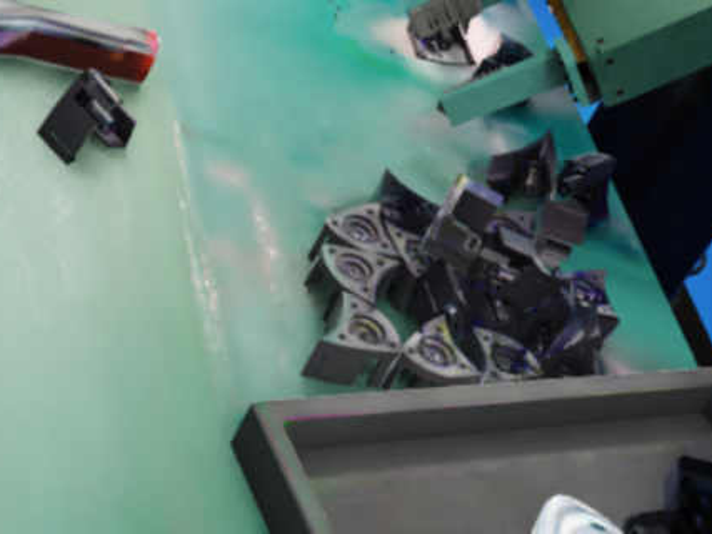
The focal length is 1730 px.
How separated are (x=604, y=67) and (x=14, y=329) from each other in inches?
18.42

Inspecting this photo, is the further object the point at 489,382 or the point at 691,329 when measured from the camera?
the point at 691,329

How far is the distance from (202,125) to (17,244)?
0.248m

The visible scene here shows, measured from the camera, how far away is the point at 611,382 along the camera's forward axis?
1362mm

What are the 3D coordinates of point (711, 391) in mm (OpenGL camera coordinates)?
(292, -102, -1419)

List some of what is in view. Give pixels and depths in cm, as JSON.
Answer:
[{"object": "housing", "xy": [339, 229], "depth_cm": 137.6}]

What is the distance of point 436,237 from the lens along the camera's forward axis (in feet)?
4.422

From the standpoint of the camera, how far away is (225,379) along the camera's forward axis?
4.151 feet

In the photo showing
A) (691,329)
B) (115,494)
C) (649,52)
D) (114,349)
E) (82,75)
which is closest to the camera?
(649,52)

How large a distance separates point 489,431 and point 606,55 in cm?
40.3

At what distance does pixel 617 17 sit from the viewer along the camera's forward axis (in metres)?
1.016

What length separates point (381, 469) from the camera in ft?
4.092

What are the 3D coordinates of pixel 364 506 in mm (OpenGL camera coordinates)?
(6, -168, -1215)

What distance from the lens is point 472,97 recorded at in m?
1.042

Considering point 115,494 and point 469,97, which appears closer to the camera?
point 469,97

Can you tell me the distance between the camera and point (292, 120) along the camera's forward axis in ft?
5.017

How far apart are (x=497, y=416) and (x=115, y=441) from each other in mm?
300

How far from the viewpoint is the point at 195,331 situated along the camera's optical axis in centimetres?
129.0
